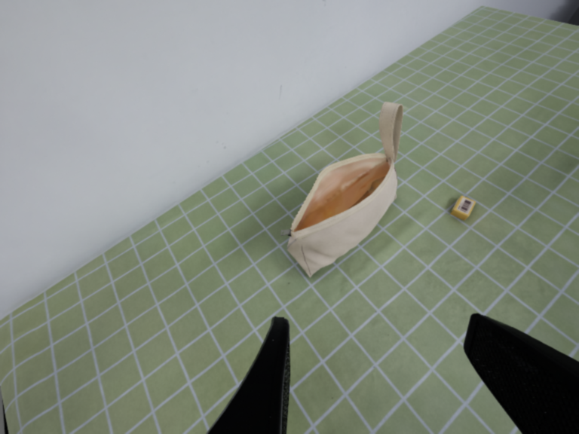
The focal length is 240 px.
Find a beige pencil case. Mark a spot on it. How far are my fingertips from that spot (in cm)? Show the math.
Where the fingertips would meet: pixel (377, 331), depth ~ 10.1 cm
Beige pencil case: pixel (337, 209), depth ~ 38.1 cm
Forward = object depth - fingertip depth = 38.1 - 10.1 = 28.0 cm
Right of the fingertips ~ 3.9 cm
Down from the fingertips ~ -5.9 cm
Straight-line distance = sqrt(forward**2 + right**2 + down**2) = sqrt(28.0**2 + 3.9**2 + (-5.9)**2) = 28.9 cm
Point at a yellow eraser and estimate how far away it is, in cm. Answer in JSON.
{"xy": [462, 210], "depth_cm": 36.2}
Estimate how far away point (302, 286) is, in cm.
34.2
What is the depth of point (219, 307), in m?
0.339
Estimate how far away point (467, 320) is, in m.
0.298
